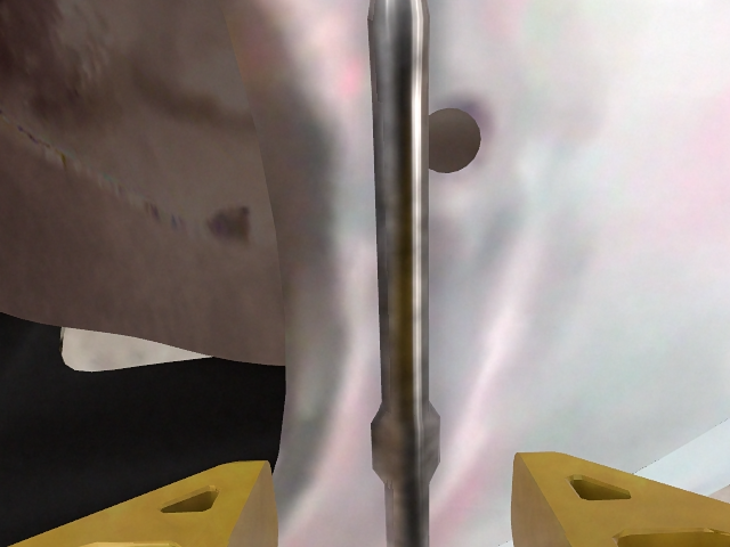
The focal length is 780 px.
dist the spot at pixel <110, 258> to the pointed metal rod at <402, 68>? Round it.
About 27 cm.
In this picture, how far from the camera is the spot at pixel <110, 258>? Round it.
About 33 cm.
What's the camera depth reading for the pointed metal rod at <402, 68>? Round it.
Close to 9 cm.
